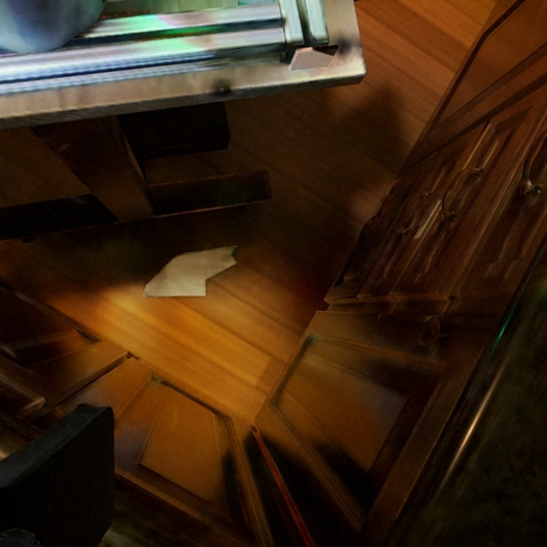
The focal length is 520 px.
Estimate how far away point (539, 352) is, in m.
0.40
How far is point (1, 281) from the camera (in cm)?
103.8
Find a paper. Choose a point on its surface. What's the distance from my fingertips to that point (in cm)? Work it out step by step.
Where the fingertips would meet: pixel (332, 435), depth ≈ 11.0 cm
Paper: pixel (186, 279), depth ≈ 126.3 cm
Ahead = object depth − fingertip depth = 126.3 − 11.0 = 115.3 cm
Right of the fingertips ≈ -22.6 cm
Down from the fingertips ≈ -2.0 cm
Straight-line distance = √(ahead² + right² + down²) = √(115.3² + (-22.6)² + (-2.0)²) = 117.5 cm
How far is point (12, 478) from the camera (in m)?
0.06
